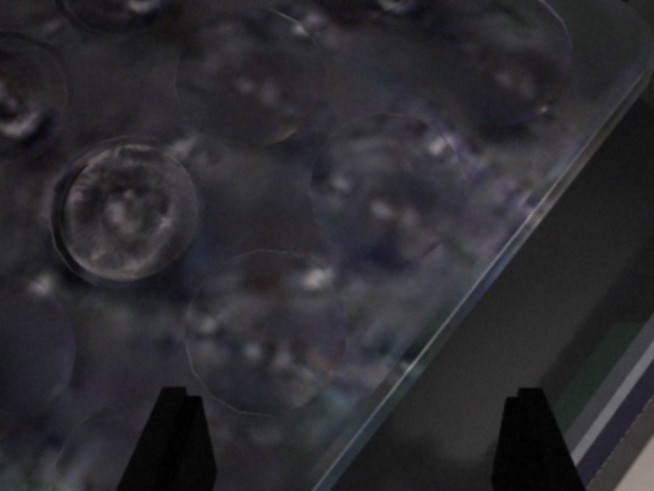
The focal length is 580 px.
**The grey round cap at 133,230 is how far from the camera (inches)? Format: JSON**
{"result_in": 7.4}

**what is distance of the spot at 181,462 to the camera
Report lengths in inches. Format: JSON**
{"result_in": 3.7}

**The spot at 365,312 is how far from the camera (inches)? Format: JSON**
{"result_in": 7.1}

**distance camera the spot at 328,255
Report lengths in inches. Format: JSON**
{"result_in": 7.2}

